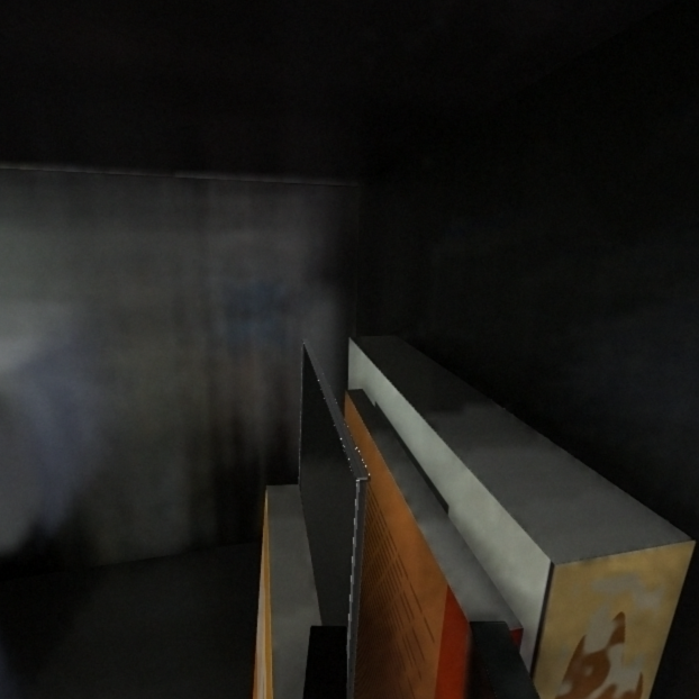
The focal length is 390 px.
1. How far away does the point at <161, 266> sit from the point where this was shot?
30.6 cm
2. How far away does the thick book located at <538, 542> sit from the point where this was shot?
7.6 cm
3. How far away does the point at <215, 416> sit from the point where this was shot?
34.7 cm
